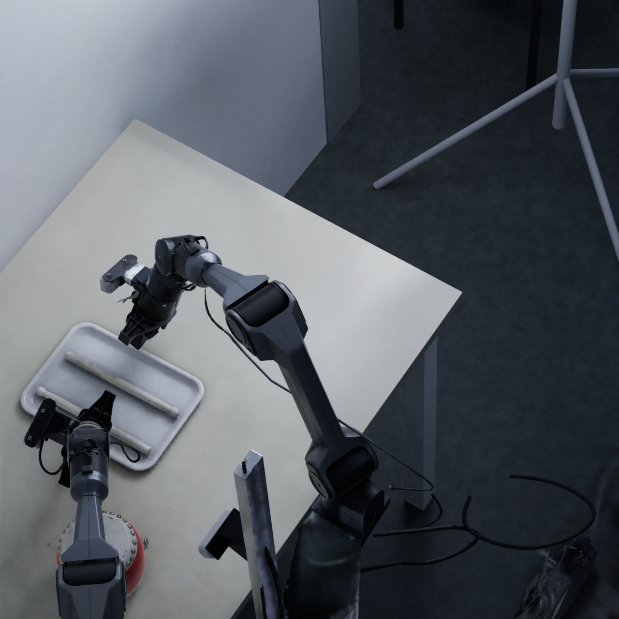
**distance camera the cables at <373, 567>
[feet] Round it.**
11

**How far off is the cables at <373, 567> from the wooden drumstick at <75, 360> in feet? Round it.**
2

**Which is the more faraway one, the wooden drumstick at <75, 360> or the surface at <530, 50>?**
surface at <530, 50>

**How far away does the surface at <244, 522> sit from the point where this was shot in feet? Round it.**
9

